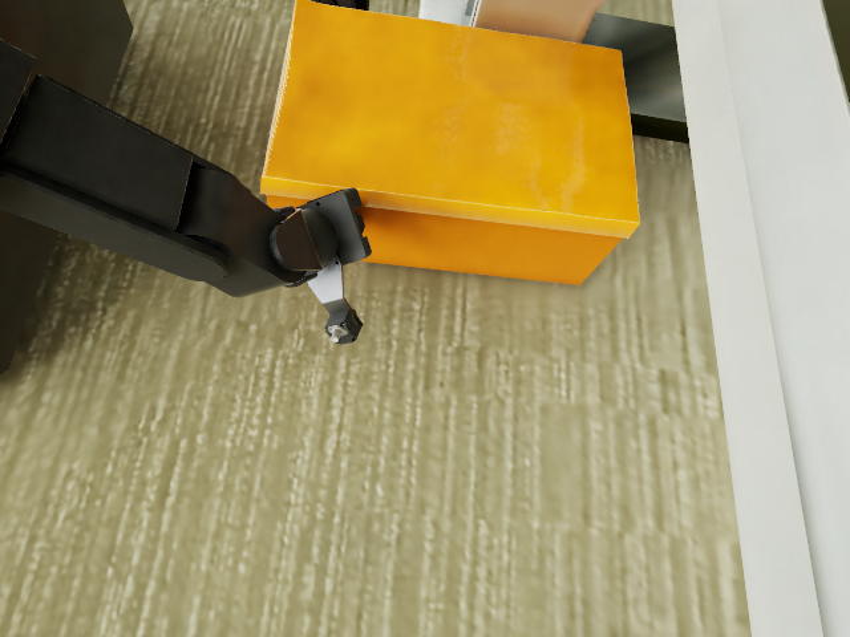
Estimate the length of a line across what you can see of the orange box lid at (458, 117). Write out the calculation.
Actual span ≈ 39.5 cm
Endpoints: (277, 96), (632, 138)
Span in the image = √((632 − 277)² + (138 − 96)²) = 357 px
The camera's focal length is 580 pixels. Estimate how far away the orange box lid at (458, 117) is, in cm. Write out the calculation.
Distance from the camera = focal length × actual span / span in the image = 580 × 39.5 / 357 = 64.2 cm
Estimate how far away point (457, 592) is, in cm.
61.2
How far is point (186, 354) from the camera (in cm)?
66.5
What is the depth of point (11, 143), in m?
0.327
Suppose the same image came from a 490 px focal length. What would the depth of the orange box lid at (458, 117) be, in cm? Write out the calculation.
Distance from the camera = focal length × actual span / span in the image = 490 × 39.5 / 357 = 54.2 cm
